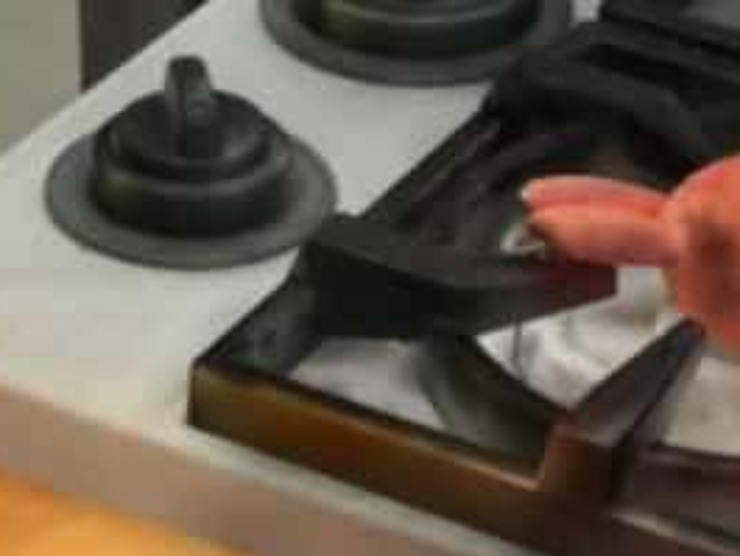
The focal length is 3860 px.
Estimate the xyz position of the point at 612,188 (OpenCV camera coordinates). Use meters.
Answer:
(0.040, -0.015, 0.633)

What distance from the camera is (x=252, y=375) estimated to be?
60.9 cm

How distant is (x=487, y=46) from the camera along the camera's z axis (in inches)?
28.12

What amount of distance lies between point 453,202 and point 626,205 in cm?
3.5

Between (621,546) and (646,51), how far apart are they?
0.145m

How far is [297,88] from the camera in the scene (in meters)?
0.708

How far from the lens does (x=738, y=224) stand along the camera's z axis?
1.987ft

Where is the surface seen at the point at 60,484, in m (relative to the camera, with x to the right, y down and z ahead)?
(-0.050, 0.033, 0.627)

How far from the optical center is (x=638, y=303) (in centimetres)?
64.6

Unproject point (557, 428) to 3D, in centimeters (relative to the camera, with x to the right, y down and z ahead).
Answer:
(2.8, 2.3, 58.3)

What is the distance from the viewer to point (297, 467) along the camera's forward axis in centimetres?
60.7

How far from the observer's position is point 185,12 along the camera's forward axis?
135.9 cm

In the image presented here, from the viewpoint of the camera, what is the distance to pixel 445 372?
614 millimetres

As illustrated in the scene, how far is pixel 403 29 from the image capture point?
708mm
